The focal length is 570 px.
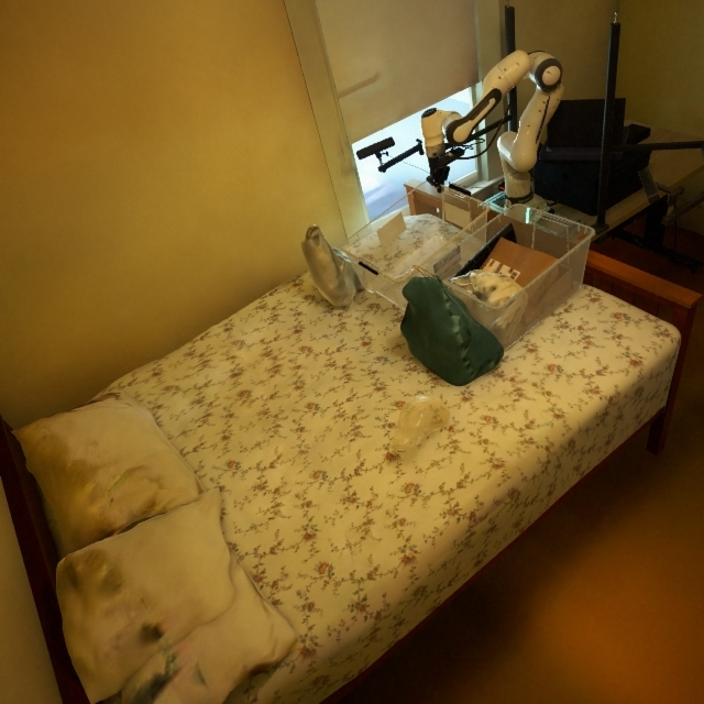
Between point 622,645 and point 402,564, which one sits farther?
point 622,645

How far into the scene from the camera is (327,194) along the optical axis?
2.866 m

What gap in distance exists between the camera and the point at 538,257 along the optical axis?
220.0 centimetres

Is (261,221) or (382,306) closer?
(382,306)

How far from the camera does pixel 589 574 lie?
2.255m

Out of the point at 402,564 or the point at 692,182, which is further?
the point at 692,182

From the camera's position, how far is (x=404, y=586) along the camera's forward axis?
160.1 centimetres

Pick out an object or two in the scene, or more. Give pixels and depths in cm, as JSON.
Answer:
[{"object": "clear bag", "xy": [428, 414], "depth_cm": 184.3}, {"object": "pillow", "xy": [228, 659], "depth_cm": 144.3}, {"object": "container", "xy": [545, 294], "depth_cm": 212.0}, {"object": "dark green bag", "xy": [457, 348], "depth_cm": 193.1}, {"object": "grey bag", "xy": [332, 272], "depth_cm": 242.9}]

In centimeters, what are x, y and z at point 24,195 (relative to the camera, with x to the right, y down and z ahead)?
(-125.4, -60.1, 220.1)

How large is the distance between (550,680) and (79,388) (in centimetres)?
233.0

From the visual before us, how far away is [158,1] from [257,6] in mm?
387

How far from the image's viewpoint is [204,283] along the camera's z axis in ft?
9.095

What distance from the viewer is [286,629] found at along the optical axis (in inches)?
60.66

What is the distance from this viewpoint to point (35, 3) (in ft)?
6.336

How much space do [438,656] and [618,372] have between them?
49.00 inches

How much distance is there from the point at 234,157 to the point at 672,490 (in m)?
2.364

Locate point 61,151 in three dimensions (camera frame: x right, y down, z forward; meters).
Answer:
(-1.109, -0.765, 2.187)

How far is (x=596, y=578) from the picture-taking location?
2239 mm
